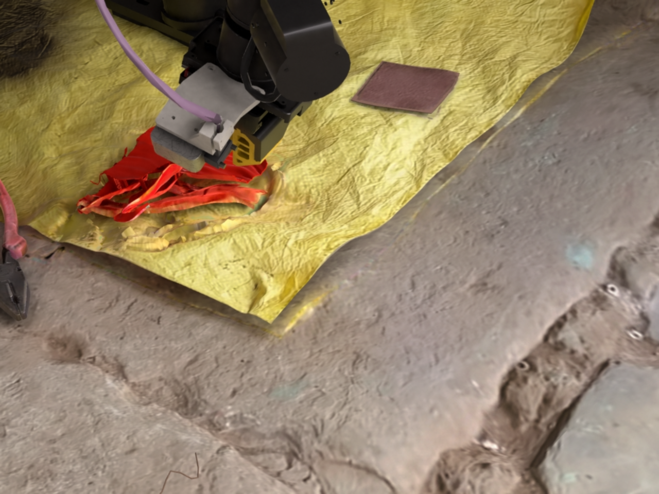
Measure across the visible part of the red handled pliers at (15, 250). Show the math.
True size ≈ 2.0 cm
Edge pixels: (2, 250), (27, 250)
Apparent size = 27 - 2 = 25 px
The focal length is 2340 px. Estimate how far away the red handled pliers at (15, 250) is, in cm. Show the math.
Depth = focal length * true size / apparent size = 2340 * 2.0 / 25 = 187.2 cm
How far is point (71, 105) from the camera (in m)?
2.028
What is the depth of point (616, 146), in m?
1.868
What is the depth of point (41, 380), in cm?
176.5
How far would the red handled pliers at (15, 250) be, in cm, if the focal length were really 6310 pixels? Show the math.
Depth = focal length * true size / apparent size = 6310 * 2.0 / 25 = 504.8 cm
